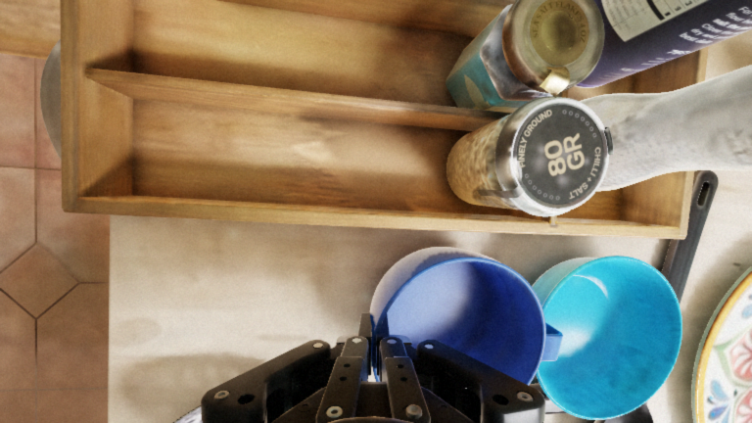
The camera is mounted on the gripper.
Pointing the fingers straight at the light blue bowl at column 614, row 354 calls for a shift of 7.6 inches to the right and 1.7 inches down.
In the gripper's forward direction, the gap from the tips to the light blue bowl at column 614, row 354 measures 1.8 inches.
